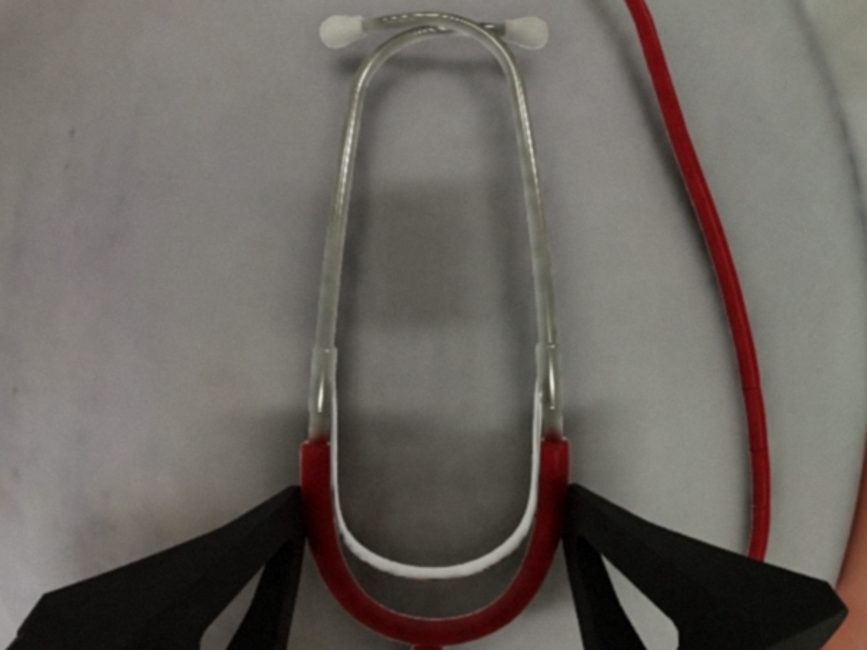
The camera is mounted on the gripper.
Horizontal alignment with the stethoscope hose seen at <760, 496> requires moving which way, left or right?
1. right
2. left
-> 1.
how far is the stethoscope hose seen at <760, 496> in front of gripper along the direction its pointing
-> 12 mm
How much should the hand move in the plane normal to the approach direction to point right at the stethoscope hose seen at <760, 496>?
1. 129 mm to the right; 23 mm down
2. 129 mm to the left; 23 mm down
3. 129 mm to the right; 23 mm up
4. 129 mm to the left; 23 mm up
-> 1.
